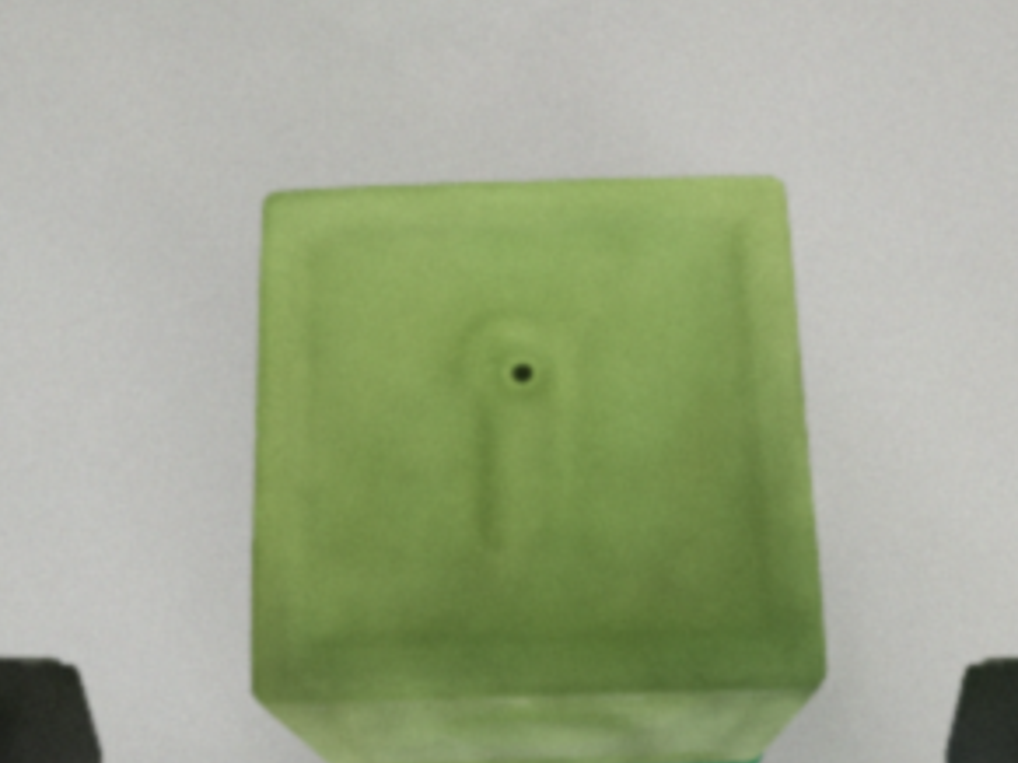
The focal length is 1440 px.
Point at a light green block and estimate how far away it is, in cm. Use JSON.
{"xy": [582, 540], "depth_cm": 13.8}
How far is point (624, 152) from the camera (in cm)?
38.7
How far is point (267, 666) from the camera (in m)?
0.14
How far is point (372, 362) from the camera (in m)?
0.14
